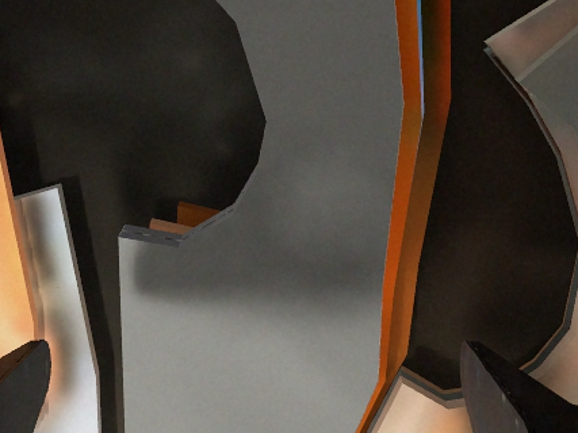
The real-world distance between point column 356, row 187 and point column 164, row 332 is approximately 4.3cm.
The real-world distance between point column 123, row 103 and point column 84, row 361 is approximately 5.1cm.
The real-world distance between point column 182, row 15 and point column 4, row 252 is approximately 5.3cm.
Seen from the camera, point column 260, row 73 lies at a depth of 14.4cm.
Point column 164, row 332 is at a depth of 15.9cm.
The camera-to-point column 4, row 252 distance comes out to 16.1cm.
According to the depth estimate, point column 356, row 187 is 15.1cm from the camera.
